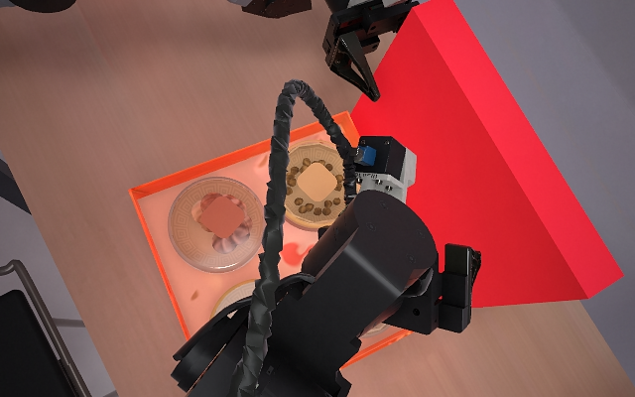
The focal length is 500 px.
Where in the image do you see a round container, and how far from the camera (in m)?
(228,236), 0.581 m

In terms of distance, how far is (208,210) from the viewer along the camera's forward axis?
0.58 meters

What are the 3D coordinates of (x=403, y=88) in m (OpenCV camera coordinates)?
(0.090, -0.115, 0.527)

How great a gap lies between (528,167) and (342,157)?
0.18 meters

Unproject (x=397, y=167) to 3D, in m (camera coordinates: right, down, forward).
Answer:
(0.061, -0.024, 0.381)

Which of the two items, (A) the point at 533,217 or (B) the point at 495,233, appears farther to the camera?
(B) the point at 495,233

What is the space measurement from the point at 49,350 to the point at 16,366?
0.06 metres

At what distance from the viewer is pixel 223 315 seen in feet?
0.90

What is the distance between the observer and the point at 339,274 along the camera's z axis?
0.25 meters

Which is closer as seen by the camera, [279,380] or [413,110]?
[279,380]

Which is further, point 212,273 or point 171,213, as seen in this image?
point 212,273

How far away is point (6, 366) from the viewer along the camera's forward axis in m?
0.88

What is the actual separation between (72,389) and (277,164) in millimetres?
934

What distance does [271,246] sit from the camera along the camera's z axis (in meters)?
0.20

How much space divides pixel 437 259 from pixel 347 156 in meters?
0.10

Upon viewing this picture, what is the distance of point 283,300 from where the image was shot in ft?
0.90

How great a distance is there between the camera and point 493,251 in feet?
1.66

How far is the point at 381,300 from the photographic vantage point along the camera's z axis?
250mm
